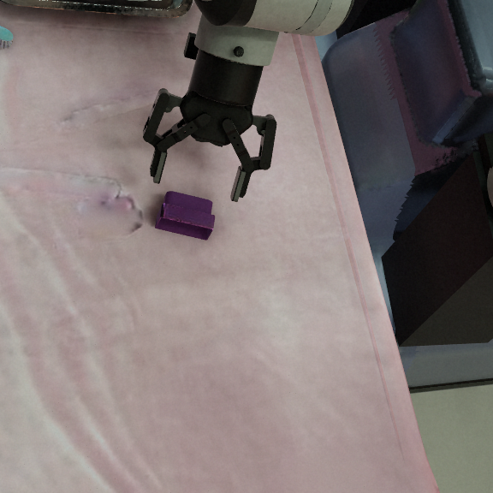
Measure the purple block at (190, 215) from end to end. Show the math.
Physical size ≈ 6.5 cm
Edges: (160, 208), (214, 221)
Size in pixels = √((214 − 160)² + (221 − 208)²) = 56 px
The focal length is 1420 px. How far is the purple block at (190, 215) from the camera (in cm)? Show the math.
Depth = focal length × physical size / size in pixels = 1420 × 6.5 / 56 = 164.8 cm
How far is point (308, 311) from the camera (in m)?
1.645
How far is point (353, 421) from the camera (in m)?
1.601
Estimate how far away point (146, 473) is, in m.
1.520
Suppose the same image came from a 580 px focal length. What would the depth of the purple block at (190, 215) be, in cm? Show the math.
Depth = focal length × physical size / size in pixels = 580 × 6.5 / 56 = 67.3 cm
